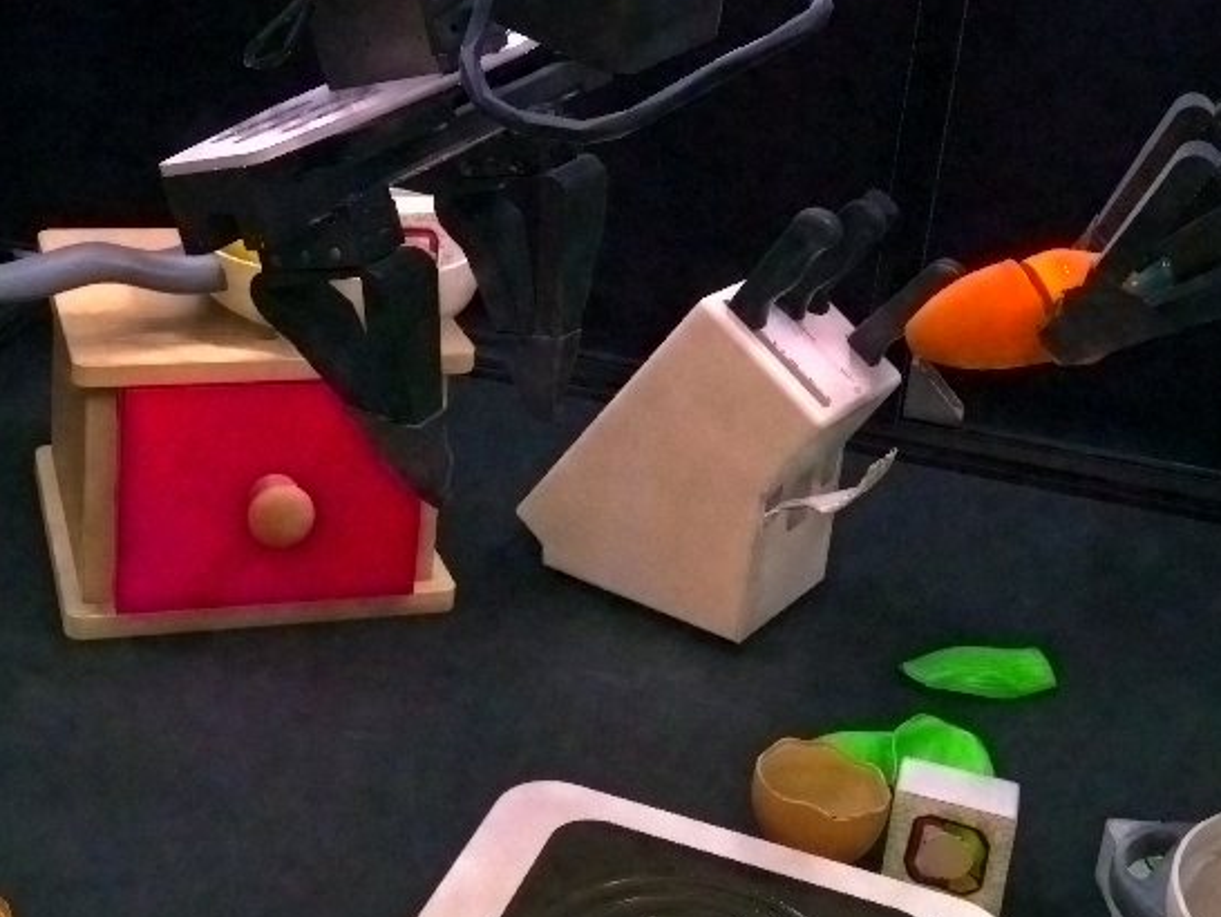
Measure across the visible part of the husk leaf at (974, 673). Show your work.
Physical size ~ 5.9 cm
Endpoints: (903, 673), (1053, 673)
Size in the image = 1053 - 903 = 150 px
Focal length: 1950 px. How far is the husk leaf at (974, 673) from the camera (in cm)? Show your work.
Distance from the camera = focal length * physical size / size in the image = 1950 * 5.9 / 150 = 76.7 cm
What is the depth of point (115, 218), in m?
1.055
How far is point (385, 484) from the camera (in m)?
0.728
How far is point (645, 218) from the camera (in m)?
0.969
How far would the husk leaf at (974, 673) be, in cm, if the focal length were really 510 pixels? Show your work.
Distance from the camera = focal length * physical size / size in the image = 510 * 5.9 / 150 = 20.1 cm
